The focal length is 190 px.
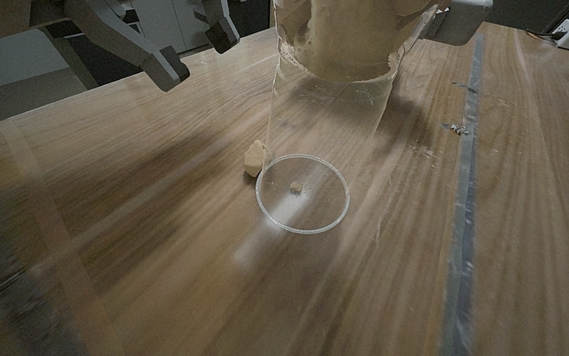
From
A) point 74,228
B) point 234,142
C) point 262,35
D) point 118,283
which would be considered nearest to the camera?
point 118,283

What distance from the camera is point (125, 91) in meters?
0.279

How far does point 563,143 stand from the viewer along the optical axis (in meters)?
0.279

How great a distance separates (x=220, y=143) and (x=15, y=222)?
177mm

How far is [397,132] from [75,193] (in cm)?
36.8

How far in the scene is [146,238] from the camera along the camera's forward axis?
0.513 ft

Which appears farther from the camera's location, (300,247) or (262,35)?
(262,35)

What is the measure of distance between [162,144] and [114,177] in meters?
0.056

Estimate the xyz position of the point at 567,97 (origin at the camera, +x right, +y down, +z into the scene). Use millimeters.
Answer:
(547, -155, 373)

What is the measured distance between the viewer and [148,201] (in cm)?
17.7

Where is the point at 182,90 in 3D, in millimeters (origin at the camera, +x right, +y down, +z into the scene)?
(-153, -131, 290)

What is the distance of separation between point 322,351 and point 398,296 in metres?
0.069

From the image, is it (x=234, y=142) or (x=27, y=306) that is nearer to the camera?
(x=27, y=306)

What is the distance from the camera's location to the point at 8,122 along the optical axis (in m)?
0.224

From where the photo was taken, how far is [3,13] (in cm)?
6.9

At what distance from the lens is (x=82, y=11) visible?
0.087m

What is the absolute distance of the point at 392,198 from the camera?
0.199 metres

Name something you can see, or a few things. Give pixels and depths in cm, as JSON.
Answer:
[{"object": "clear cup", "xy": [319, 163], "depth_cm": 11.2}]
